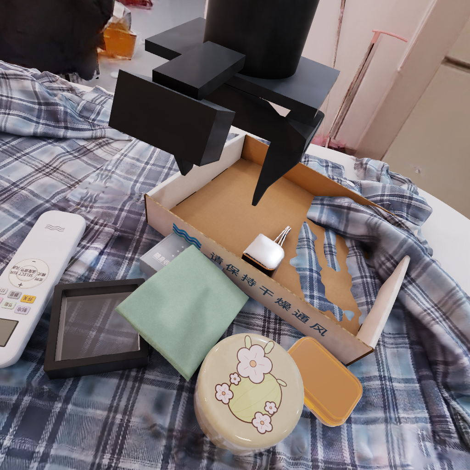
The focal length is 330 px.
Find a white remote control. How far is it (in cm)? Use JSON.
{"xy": [59, 231], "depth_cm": 30.8}
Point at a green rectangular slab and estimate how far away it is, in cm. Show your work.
Position in the image: (187, 326)
Edges: (152, 275), (218, 339)
Span in the image = √((218 − 152)² + (339 − 275)²) = 92 px
Actual span ≈ 7.2 cm
Distance = focal length × actual span / span in the image = 330 × 7.2 / 92 = 25.8 cm
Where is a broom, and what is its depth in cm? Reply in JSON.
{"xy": [338, 30], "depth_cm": 148.9}
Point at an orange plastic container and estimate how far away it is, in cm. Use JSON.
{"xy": [332, 393], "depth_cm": 25.3}
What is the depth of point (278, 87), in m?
0.175
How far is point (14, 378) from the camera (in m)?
0.230
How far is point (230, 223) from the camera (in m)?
0.376
